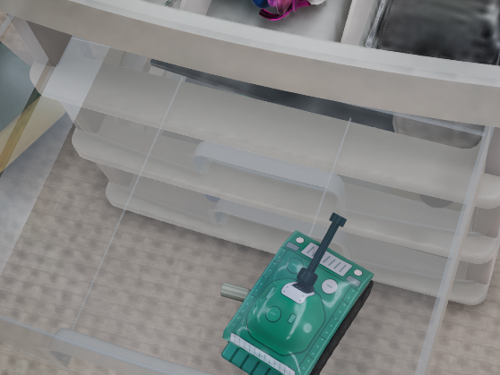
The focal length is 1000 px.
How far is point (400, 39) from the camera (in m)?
0.340
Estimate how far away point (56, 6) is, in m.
0.361
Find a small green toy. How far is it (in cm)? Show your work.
Position in the image: (311, 276)
Edges: (227, 361), (358, 265)
Apparent size = √((358 − 227)² + (361 − 265)²) = 162 px
True size ≈ 5.8 cm
Depth = focal length × true size ÷ apparent size = 1000 × 5.8 ÷ 162 = 35.8 cm
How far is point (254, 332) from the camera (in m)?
0.346
